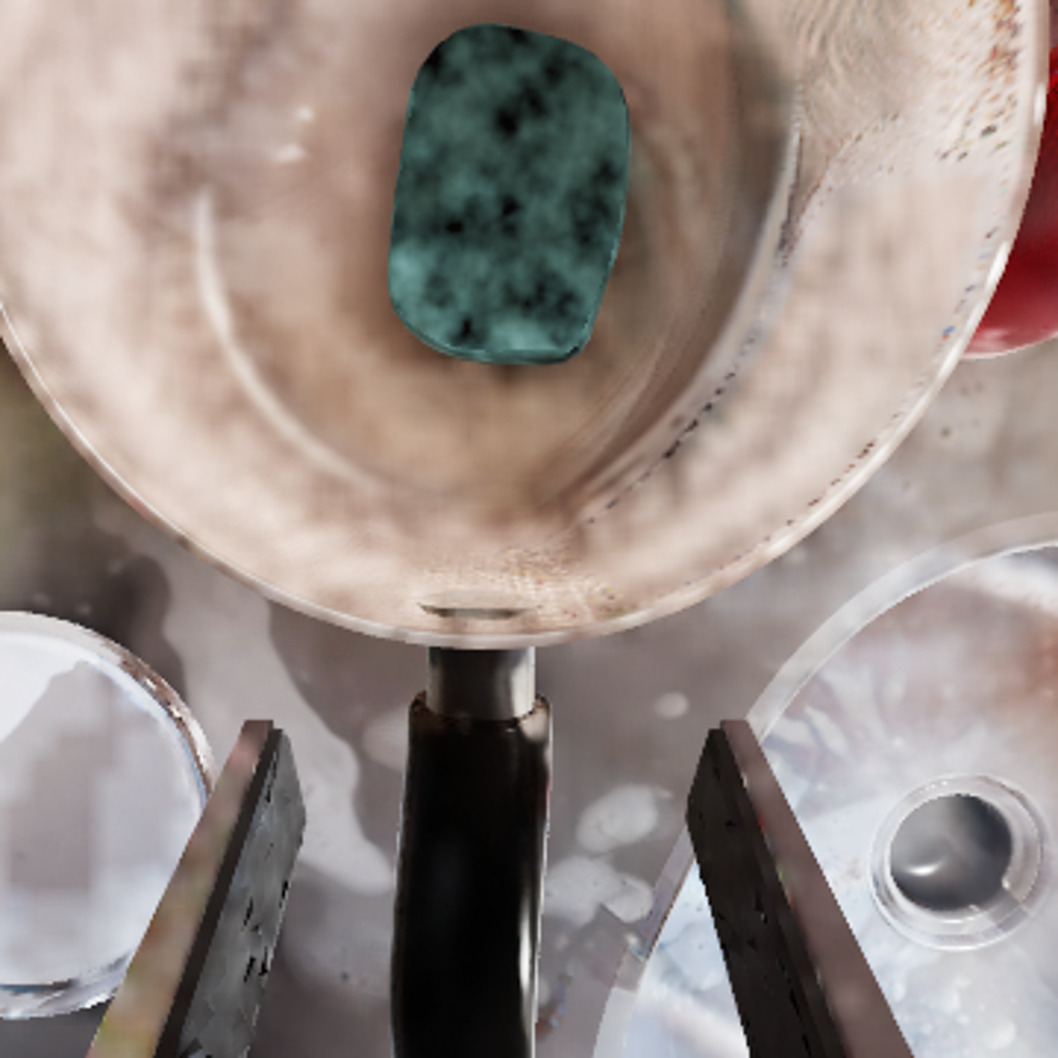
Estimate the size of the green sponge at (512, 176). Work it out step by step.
Physical size: about 7.4 cm
Edge pixels: (486, 363), (533, 32)
Size in pixels = sqrt((533 - 486)^2 + (363 - 32)^2) = 334 px
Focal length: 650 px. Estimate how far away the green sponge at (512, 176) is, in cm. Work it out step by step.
Distance from the camera = focal length * physical size / size in pixels = 650 * 7.4 / 334 = 14.4 cm
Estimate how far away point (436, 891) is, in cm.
12.0
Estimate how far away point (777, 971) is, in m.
0.075
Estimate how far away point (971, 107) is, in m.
0.121
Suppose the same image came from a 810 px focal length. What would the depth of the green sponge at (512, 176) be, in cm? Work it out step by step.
Distance from the camera = focal length * physical size / size in pixels = 810 * 7.4 / 334 = 17.9 cm
